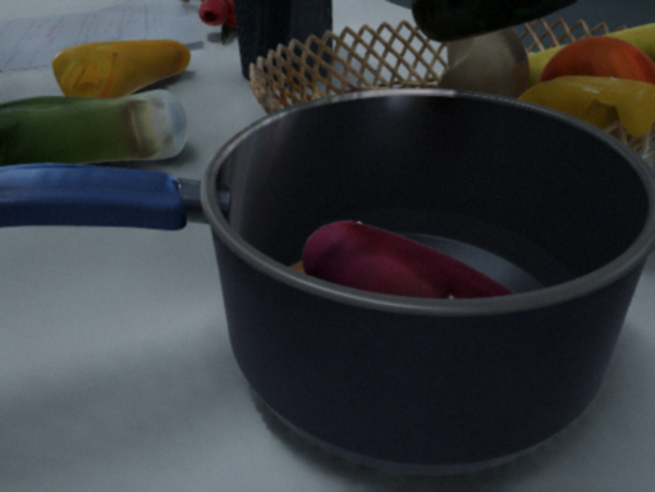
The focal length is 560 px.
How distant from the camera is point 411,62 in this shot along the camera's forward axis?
1.952 ft

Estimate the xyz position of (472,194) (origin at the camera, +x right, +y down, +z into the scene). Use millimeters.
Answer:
(76, -27, 291)

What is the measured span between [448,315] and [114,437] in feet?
0.49

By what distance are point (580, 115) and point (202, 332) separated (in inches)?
8.94

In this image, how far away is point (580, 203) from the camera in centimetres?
24.2

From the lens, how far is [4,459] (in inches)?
8.39

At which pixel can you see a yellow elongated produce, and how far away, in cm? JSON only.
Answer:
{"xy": [134, 62], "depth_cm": 51.6}

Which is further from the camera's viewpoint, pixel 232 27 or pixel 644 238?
pixel 232 27

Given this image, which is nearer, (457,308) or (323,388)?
(457,308)

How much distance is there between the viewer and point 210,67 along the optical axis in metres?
0.60

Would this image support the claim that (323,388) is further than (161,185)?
No

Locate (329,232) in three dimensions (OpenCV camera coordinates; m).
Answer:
(0.001, -0.005, 0.211)

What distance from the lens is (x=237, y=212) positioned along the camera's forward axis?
0.24m

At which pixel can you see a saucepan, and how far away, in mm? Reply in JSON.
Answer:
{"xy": [518, 199], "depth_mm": 275}

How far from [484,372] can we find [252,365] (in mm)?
83

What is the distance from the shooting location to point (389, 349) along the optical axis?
6.04 inches

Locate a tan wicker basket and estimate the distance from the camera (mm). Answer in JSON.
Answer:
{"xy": [262, 94], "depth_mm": 341}

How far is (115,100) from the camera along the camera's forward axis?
1.322 feet

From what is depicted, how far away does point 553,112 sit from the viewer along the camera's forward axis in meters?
0.24

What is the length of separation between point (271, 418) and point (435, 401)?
0.09 meters
